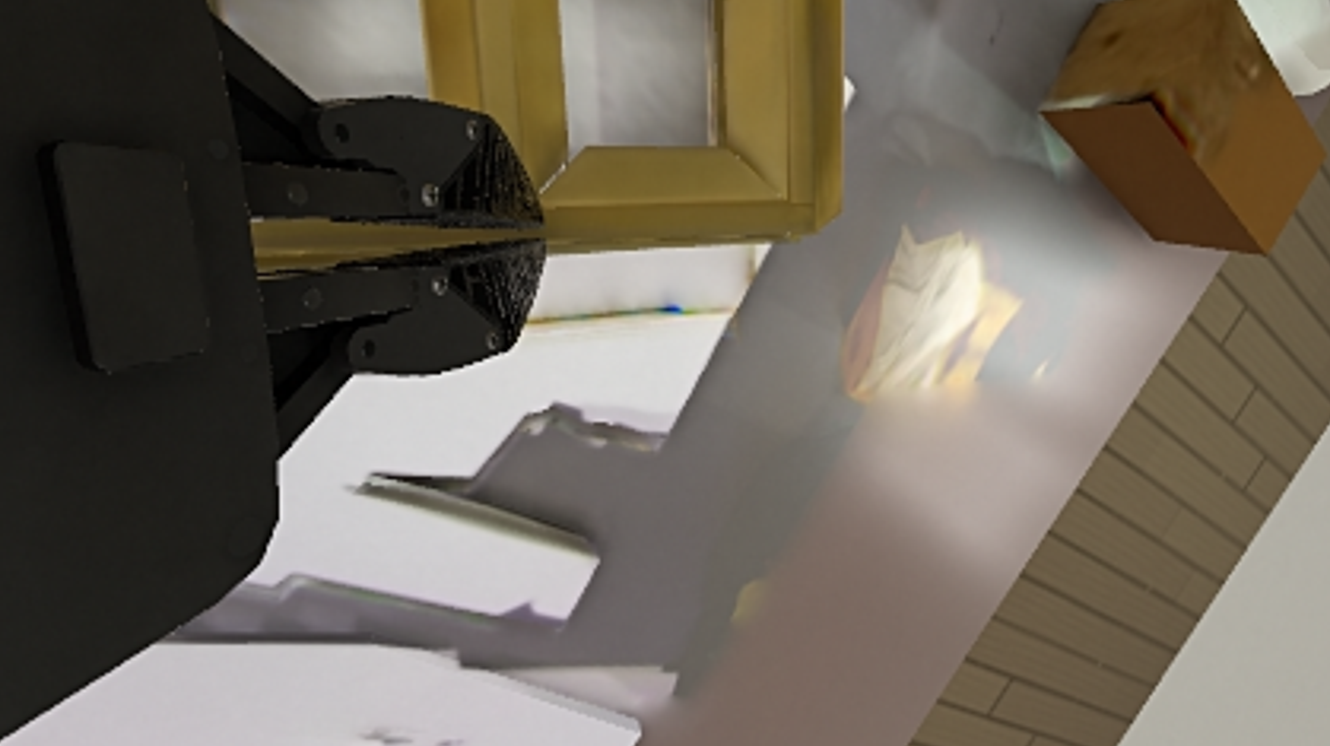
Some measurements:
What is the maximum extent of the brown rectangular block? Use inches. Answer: 7.8 in
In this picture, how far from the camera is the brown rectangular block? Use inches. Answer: 13.9 in
